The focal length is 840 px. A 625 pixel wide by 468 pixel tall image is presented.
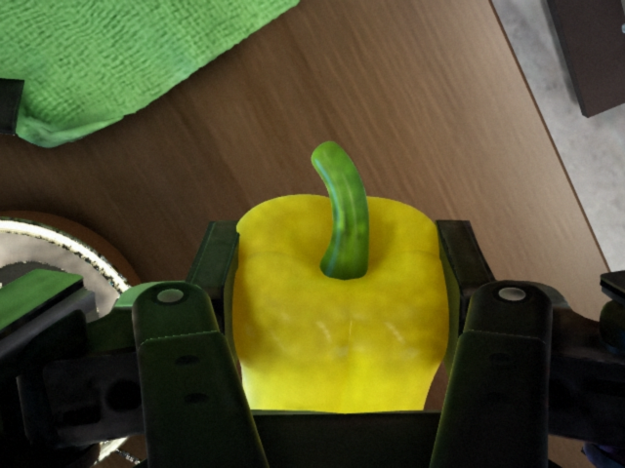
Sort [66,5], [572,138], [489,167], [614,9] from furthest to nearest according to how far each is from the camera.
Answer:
[572,138], [614,9], [489,167], [66,5]

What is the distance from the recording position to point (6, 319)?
0.384 feet

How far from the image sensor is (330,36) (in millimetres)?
286

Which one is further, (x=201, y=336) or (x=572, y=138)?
(x=572, y=138)

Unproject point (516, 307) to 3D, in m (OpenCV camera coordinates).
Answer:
(0.031, 0.011, 0.128)

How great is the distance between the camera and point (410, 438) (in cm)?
10.0

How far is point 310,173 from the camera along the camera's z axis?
0.300 meters

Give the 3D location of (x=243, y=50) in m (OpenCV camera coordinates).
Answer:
(-0.023, -0.063, 0.287)

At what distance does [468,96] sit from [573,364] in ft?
0.594

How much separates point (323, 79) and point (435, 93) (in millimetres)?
39

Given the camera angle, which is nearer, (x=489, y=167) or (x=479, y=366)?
(x=479, y=366)

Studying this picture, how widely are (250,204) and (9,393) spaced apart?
0.178 m

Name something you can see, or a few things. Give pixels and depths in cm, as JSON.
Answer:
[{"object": "yellow pepper", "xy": [323, 336], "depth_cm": 14.6}]

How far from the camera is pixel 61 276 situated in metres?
0.130

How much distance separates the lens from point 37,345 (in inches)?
4.71

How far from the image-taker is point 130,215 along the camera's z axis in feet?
0.998

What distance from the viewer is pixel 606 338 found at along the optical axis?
125 mm

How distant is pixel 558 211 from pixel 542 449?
0.232 metres
